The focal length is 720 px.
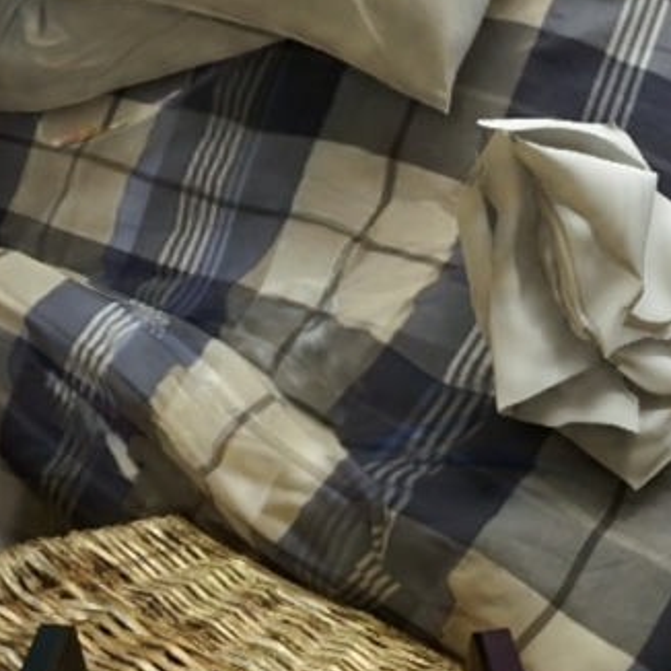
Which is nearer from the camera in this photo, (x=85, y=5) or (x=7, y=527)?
(x=85, y=5)

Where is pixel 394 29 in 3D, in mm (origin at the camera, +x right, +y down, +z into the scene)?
(44, -230, 511)

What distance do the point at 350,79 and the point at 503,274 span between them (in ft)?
0.862

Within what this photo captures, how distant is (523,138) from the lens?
455 mm

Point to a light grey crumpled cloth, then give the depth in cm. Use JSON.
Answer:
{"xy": [583, 309], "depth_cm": 48.3}

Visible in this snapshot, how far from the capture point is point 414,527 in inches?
20.77

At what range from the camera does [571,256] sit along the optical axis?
0.466m

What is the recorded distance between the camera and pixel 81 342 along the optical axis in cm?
60.9

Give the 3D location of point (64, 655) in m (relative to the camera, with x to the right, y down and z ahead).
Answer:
(-0.047, 0.054, 0.109)

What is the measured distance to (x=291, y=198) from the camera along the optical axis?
2.141ft

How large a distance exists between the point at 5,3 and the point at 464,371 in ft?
1.871

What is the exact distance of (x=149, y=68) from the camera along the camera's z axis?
2.163 feet

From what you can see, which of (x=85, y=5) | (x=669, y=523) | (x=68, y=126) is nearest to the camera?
(x=669, y=523)

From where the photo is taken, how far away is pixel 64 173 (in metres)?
0.701

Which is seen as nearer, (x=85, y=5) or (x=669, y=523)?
(x=669, y=523)

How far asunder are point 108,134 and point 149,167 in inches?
2.55

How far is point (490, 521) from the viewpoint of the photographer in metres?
0.521

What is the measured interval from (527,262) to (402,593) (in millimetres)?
279
